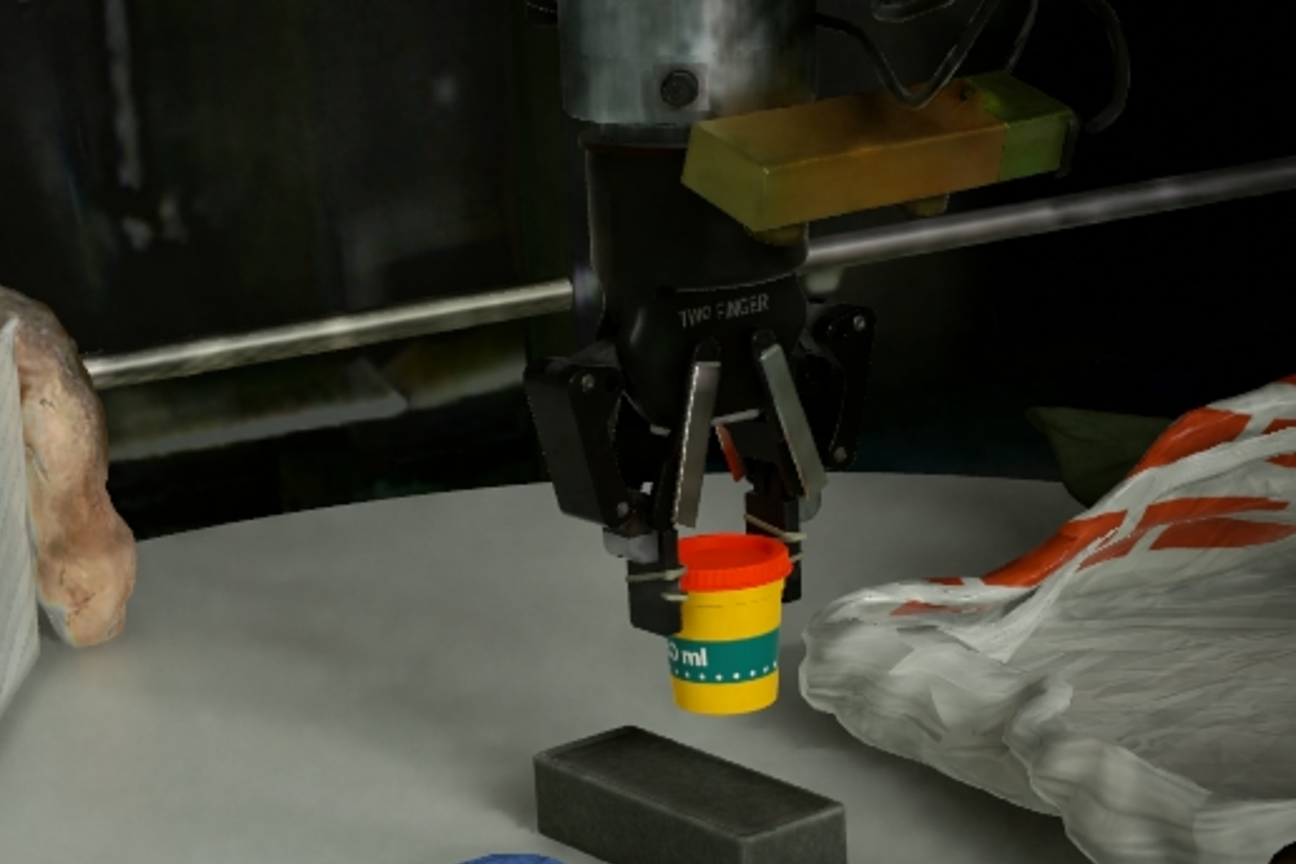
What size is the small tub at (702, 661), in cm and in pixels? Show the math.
Real span ≈ 3.9 cm
Edges: (666, 646), (777, 646)
Apparent span = 777 - 666 = 111 px
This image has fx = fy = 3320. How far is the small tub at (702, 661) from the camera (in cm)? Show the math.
Depth = focal length * real span / apparent span = 3320 * 3.9 / 111 = 116.6 cm
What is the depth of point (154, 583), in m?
1.605
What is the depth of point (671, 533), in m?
1.146
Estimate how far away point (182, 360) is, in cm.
287.0
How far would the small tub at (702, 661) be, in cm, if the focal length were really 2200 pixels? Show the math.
Depth = focal length * real span / apparent span = 2200 * 3.9 / 111 = 77.3 cm
